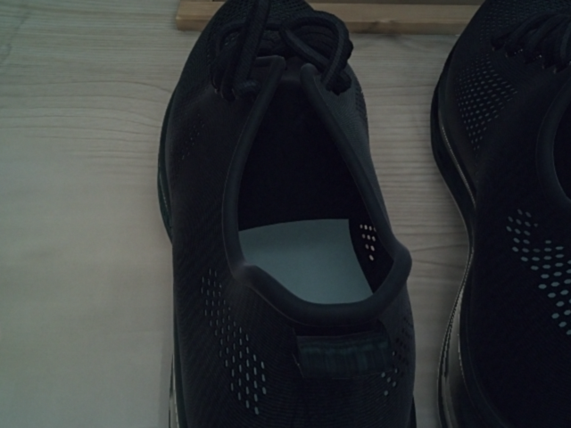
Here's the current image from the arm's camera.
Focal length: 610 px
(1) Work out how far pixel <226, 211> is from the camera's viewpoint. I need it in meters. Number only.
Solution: 0.178
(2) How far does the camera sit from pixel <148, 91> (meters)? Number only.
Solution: 0.352
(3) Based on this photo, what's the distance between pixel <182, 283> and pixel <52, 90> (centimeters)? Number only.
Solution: 21.0
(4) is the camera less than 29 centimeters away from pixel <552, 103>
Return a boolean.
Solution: True
